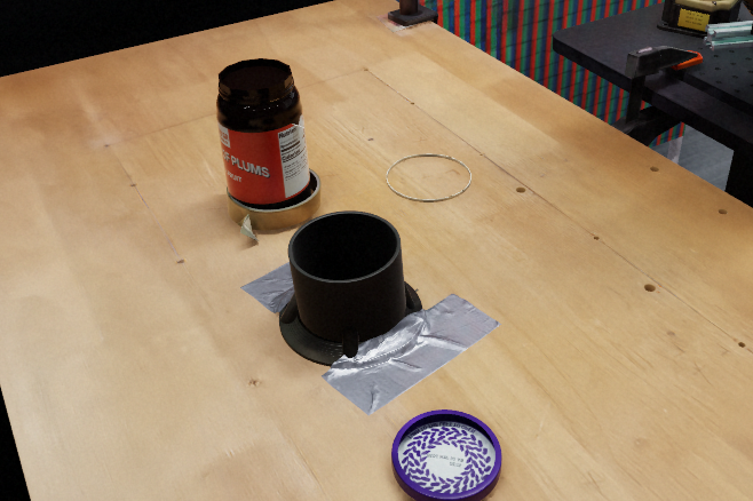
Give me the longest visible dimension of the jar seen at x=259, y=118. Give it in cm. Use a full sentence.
In the real world, the longest dimension of the jar seen at x=259, y=118 is about 12.7 cm.
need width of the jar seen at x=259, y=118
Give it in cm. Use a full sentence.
The jar seen at x=259, y=118 is approximately 7.0 cm in width.
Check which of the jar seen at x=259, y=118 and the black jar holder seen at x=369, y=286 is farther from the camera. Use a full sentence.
Of the two, the jar seen at x=259, y=118 and the black jar holder seen at x=369, y=286, the farther is the jar.
